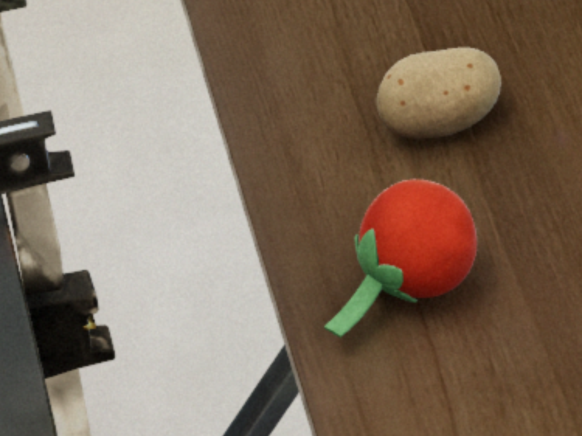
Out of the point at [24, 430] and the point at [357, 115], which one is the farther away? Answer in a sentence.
The point at [357, 115], it's more distant.
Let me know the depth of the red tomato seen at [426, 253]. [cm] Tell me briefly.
124cm from the camera.
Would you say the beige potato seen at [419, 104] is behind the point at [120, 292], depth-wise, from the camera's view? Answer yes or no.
No.
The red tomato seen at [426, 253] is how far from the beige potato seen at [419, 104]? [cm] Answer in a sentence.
The distance is about 12cm.
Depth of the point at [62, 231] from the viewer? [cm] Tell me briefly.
Looks like 242cm.
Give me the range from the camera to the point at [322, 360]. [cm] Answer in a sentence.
The camera is 125cm from the point at [322, 360].
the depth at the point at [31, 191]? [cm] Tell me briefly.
Somewhere near 124cm.
